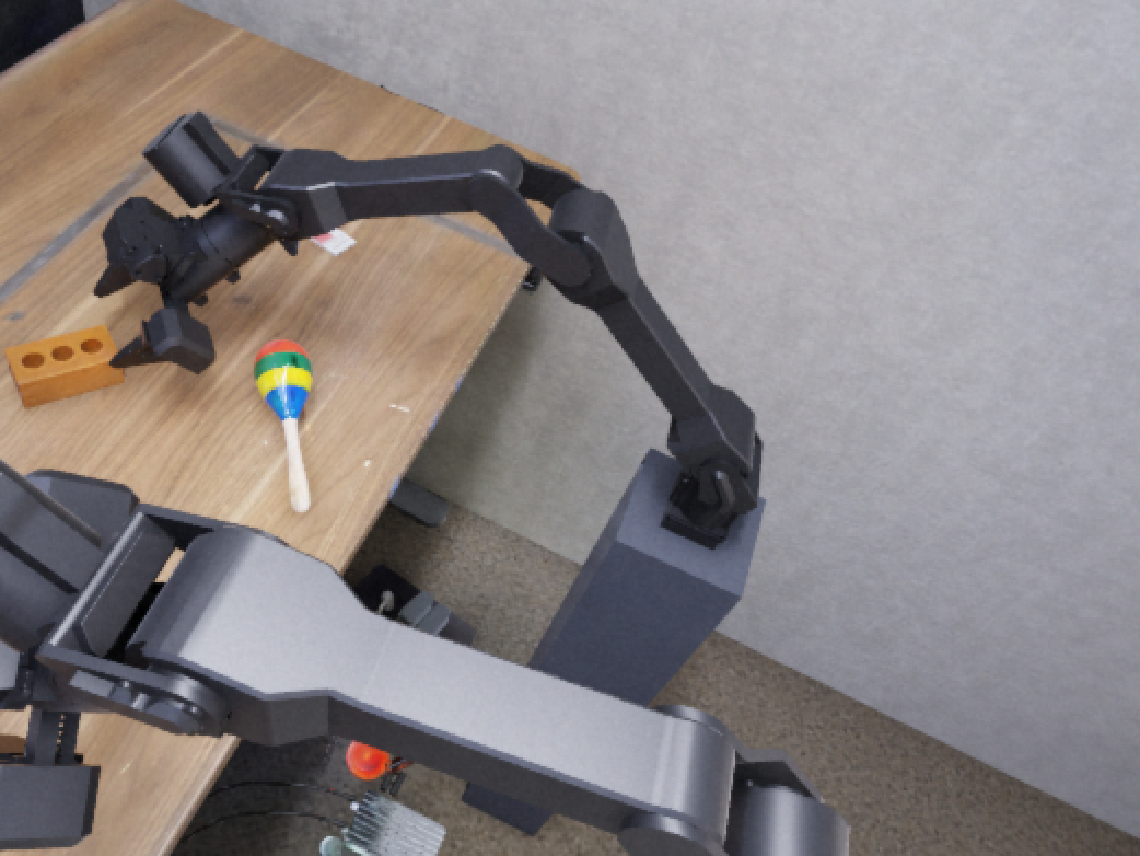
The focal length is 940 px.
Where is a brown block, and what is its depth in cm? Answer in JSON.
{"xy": [68, 357], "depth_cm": 94.6}
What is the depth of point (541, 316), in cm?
156.0
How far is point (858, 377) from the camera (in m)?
1.390
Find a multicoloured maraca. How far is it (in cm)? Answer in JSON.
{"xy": [289, 368], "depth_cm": 94.6}
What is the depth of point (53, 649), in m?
0.350
